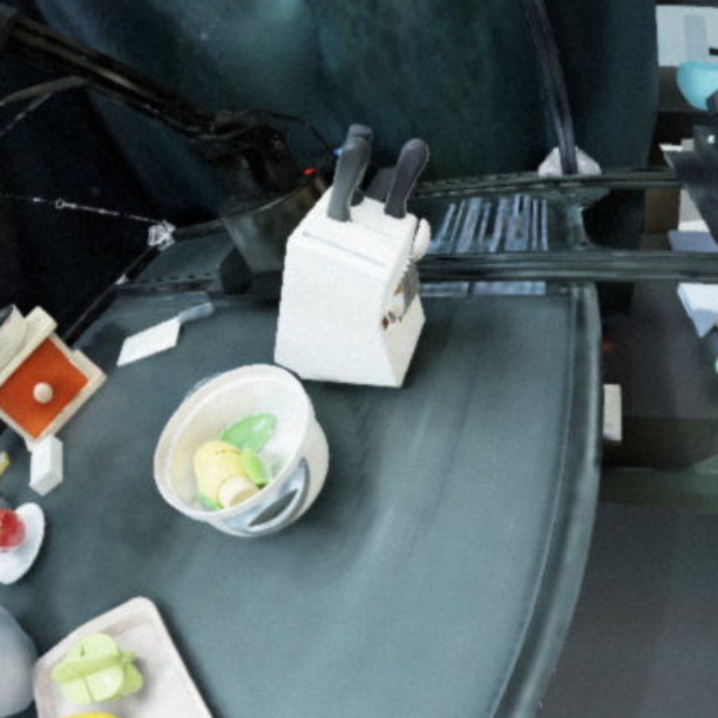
Question: Tell me the distance from the viewpoint to the spot at pixel [170, 408].
Answer: 379 mm

Question: How much larger is the depth of the small white box at [43, 458] than that of the white block at [351, 292]?
Answer: 111 mm

Question: Let me know the depth of the toy bowl at [12, 688].
Answer: 150 mm

Question: Which is closer to the camera if you compare the spot at pixel [205, 27] and the white pot at [302, 447]?
Answer: the white pot at [302, 447]

Question: The spot at pixel [392, 132] or the wooden box at [44, 364]: which one is nearer the camera?
Answer: the wooden box at [44, 364]

Question: Which has the larger distance to the camera, the spot at pixel [231, 166] or the spot at pixel [305, 578]?
Answer: the spot at pixel [231, 166]

Question: What's the distance to the spot at pixel [265, 498] from the camera position?
Answer: 214 mm

Question: What depth would a depth sensor at the camera report for the spot at pixel [600, 117]?
Answer: 364 mm

